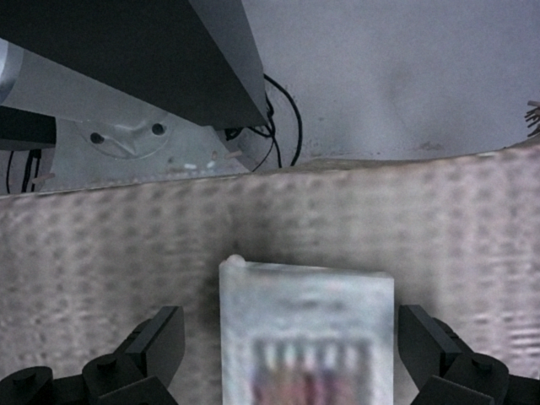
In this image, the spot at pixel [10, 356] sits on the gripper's left.
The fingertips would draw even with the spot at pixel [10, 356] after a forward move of 0.8 centimetres.
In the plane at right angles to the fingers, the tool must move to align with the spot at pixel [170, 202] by 5.2 centimetres to the left and 4.8 centimetres up.
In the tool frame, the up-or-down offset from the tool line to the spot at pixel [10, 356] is 2.2 centimetres down.
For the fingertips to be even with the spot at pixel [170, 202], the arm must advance 0.9 centimetres.
